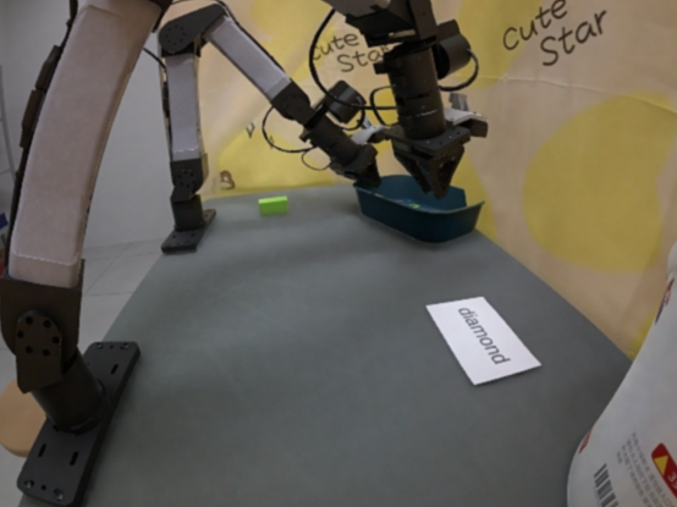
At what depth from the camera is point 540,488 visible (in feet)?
0.54

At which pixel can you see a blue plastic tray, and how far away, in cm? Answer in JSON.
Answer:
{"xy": [424, 224], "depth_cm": 51.3}

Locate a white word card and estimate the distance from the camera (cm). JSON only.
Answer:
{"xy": [499, 347], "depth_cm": 30.5}

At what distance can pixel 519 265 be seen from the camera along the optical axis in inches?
17.98

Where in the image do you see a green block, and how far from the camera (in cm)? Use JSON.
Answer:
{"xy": [273, 208], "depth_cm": 69.7}

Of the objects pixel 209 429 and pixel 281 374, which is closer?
pixel 209 429

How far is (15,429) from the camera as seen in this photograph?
0.41 meters

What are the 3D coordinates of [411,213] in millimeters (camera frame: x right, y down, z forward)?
(117, -65, 522)

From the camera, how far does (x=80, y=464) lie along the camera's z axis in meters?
0.16

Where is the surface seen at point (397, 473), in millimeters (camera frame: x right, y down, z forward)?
(43, 157, 198)

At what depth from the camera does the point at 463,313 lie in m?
0.36

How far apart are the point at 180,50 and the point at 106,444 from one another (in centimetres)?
56.8

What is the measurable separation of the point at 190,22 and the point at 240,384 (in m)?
0.56

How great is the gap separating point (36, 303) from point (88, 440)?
126 millimetres

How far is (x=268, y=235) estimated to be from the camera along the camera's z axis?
1.980 feet

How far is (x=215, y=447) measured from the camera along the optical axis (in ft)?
0.72

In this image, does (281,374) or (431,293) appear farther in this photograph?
(431,293)

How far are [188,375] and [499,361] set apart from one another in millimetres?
304

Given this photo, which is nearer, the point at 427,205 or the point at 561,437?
the point at 561,437

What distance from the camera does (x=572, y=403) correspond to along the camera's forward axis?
8.89 inches
